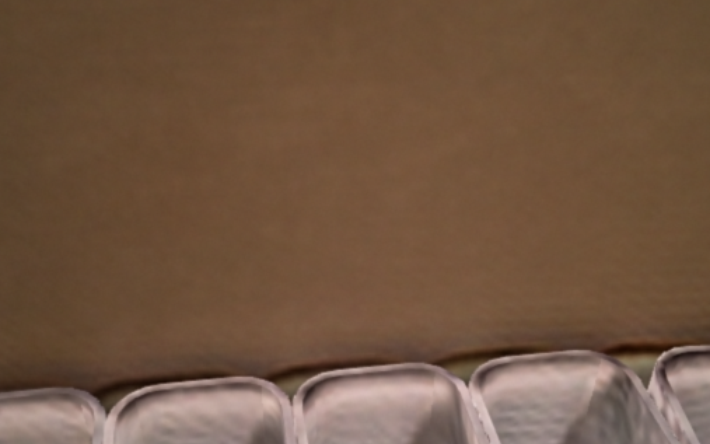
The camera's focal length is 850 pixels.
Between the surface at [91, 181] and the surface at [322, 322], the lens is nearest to the surface at [91, 181].
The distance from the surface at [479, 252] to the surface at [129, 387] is 0.067 m.
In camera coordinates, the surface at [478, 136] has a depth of 0.134 m.
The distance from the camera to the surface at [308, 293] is 0.145 m.
